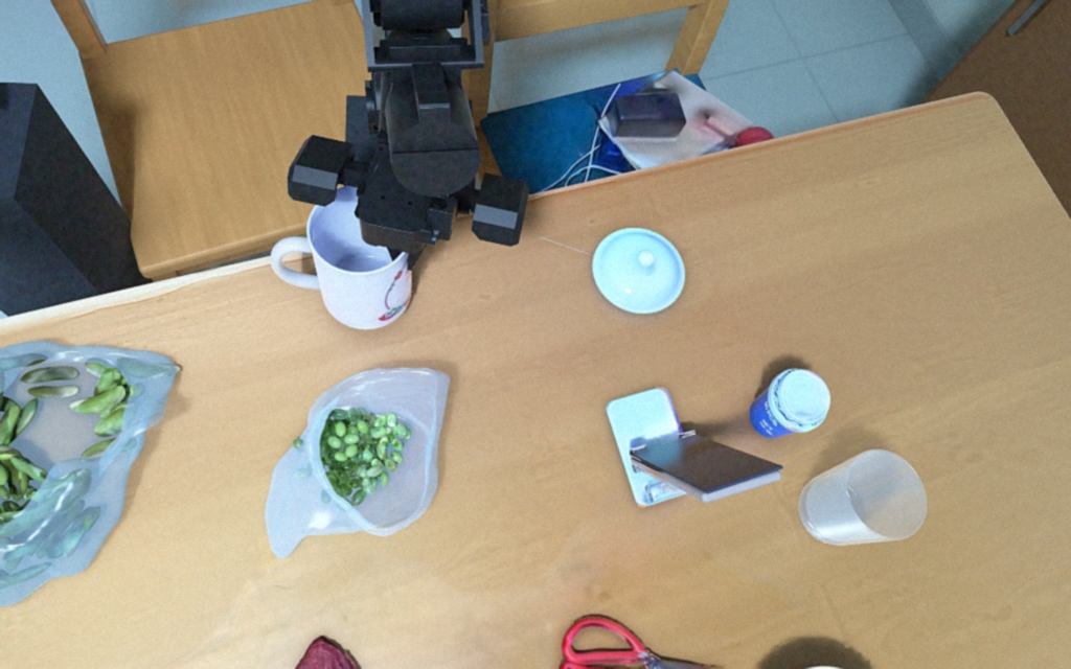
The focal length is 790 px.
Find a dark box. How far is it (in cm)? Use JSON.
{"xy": [659, 122], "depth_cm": 120.7}
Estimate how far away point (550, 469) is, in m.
0.758
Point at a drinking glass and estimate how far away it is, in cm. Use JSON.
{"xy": [862, 500], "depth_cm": 77.0}
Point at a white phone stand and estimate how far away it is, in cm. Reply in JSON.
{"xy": [655, 406], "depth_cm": 78.9}
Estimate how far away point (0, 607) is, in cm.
65.2
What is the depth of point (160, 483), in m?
0.705
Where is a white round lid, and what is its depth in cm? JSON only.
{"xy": [625, 269], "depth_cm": 82.2}
